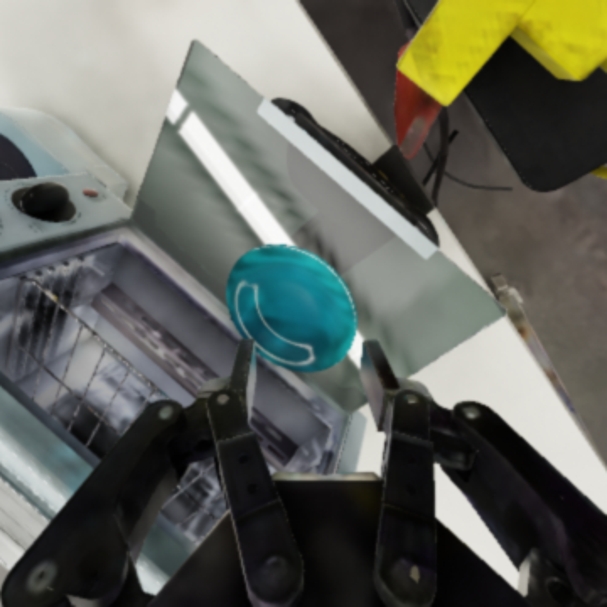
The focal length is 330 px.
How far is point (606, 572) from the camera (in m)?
0.069
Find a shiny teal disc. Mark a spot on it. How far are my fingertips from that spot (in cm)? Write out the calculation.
Where the fingertips would meet: at (307, 353), depth ≈ 16.3 cm
Shiny teal disc: at (268, 279), depth ≈ 23.7 cm
Forward = object depth − fingertip depth = 23.7 − 16.3 = 7.4 cm
Right of the fingertips ≈ -2.2 cm
Down from the fingertips ≈ -4.2 cm
Straight-line distance = √(forward² + right² + down²) = √(7.4² + (-2.2)² + (-4.2)²) = 8.8 cm
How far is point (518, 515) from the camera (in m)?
0.089
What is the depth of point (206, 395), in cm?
12.4
